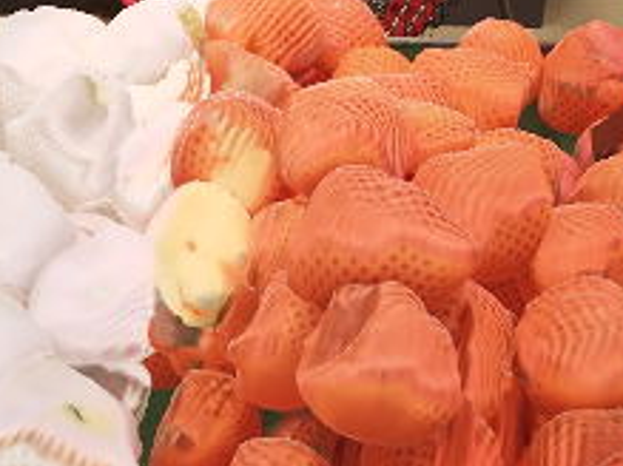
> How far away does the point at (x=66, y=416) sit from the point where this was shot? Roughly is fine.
0.57 m
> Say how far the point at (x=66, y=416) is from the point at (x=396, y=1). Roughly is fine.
1.37 m
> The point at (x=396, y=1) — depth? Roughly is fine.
1.82 m
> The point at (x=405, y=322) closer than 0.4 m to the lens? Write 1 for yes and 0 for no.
0
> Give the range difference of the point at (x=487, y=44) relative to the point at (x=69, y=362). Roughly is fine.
0.30 m
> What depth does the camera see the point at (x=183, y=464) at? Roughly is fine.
0.62 m
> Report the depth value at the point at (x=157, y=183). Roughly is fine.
0.78 m
